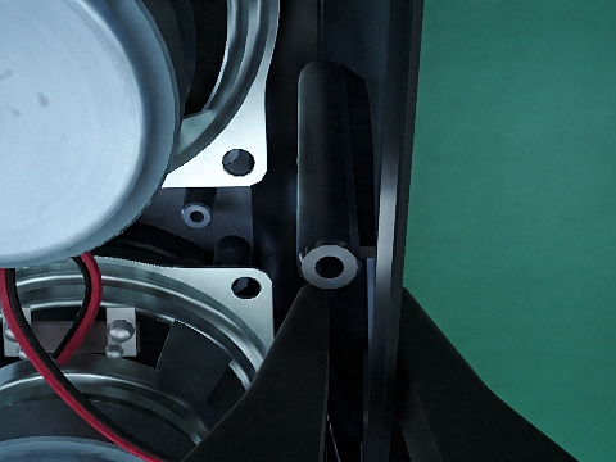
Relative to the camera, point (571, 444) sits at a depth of 23.2 cm.
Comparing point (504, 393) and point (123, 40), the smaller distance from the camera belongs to point (123, 40).
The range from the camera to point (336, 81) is 11.0 cm.
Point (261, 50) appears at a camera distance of 12.3 cm.
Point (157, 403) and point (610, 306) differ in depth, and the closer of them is point (157, 403).
